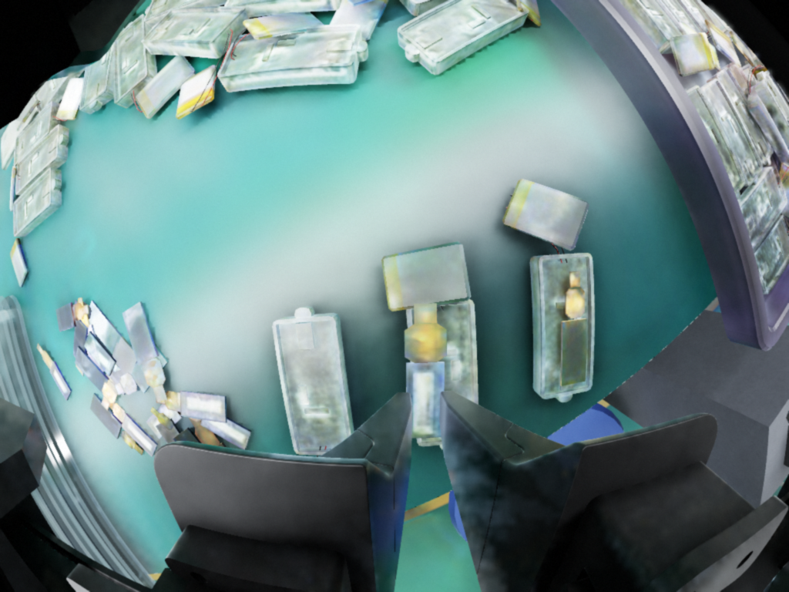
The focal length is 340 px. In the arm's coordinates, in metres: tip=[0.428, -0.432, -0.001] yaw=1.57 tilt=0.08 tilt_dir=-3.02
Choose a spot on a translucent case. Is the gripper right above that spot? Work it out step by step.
Translucent case: at (743, 136)
Where the gripper would land: (418, 382)
Offset right in the picture ≈ 0.189 m
Offset up in the picture ≈ 0.123 m
Picture right, in the arm's axes = (cos(yaw), sin(yaw)) = (cos(1.57), sin(1.57)) = (0.001, 1.000)
Picture up, in the arm's axes = (-sin(yaw), cos(yaw)) = (-1.000, 0.001)
Move = offset right · picture right + offset up · picture up = 0.189 · (0.001, 1.000) + 0.123 · (-1.000, 0.001) = (-0.123, 0.189) m
Goal = tip + move = (0.428, -0.432) + (-0.123, 0.189) = (0.305, -0.243) m
Length of the move = √((-0.123)² + 0.189²) = 0.225 m
Lined up (within 0.02 m)? 0.225 ≥ 0.02, so no
